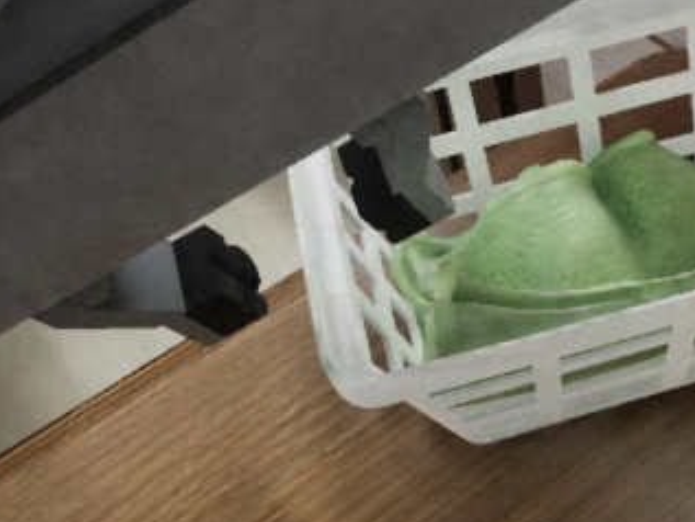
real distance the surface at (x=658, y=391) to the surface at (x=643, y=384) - 4mm
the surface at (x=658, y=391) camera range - 245mm
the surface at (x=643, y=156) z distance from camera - 263mm
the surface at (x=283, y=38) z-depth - 151mm
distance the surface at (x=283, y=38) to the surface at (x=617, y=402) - 137mm
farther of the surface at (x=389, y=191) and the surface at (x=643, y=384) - the surface at (x=643, y=384)
